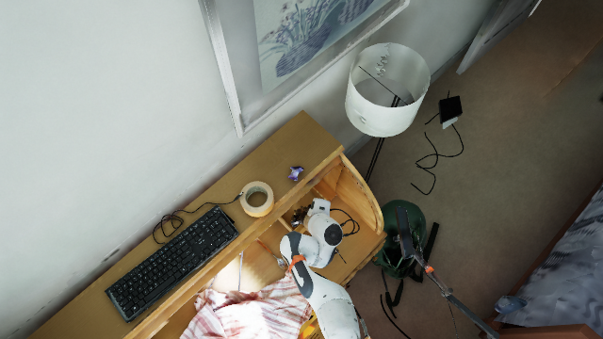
Tell me how far into the scene the tape roll at pixel (x=263, y=185) sits, measured from the camera. Round it.
5 feet
Tell me which of the black keyboard at pixel (x=159, y=270) and the spot at (x=333, y=330) sits nearer to the lens.
the spot at (x=333, y=330)
Ranking the spot at (x=249, y=327) and the spot at (x=452, y=97) by distance from the camera, which comes out farther?
the spot at (x=452, y=97)
Does the spot at (x=274, y=31) appear deeper in the image than the spot at (x=206, y=311)? Write 1 for yes and 0 for no.
0
